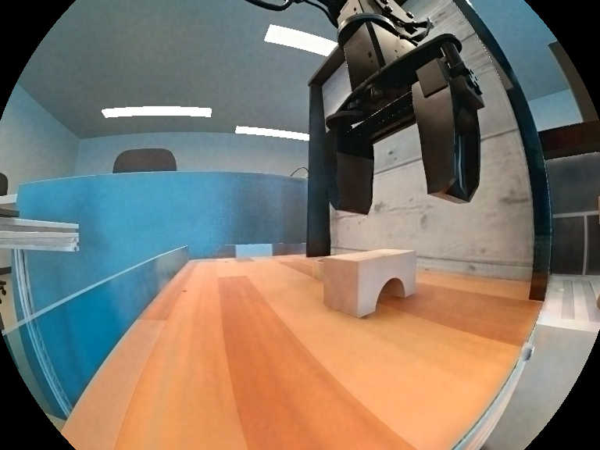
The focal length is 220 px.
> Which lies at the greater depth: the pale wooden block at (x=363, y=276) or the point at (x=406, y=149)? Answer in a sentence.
The point at (x=406, y=149) is more distant.
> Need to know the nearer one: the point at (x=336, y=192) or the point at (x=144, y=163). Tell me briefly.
Going with the point at (x=336, y=192).
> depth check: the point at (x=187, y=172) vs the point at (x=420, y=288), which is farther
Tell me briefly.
The point at (x=187, y=172).
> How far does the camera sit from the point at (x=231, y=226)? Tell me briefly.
About 453 millimetres.
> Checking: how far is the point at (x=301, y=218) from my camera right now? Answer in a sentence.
I'd estimate 517 millimetres.
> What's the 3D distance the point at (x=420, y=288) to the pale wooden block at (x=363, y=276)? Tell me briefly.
73 millimetres
